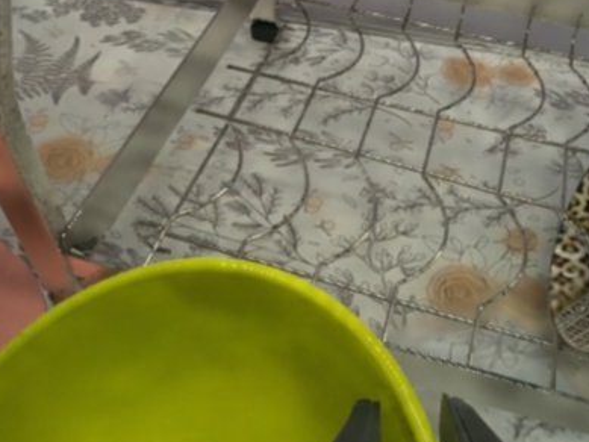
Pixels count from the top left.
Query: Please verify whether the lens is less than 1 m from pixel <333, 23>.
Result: Yes.
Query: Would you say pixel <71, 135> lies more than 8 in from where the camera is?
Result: Yes.
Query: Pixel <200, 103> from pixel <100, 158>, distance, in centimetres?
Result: Around 7.6 cm.
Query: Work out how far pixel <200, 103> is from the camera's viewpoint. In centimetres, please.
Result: Around 43.1 cm.
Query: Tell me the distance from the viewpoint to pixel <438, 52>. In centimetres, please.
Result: Around 46.3 cm.
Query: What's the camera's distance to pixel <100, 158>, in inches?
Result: Around 15.8 in.
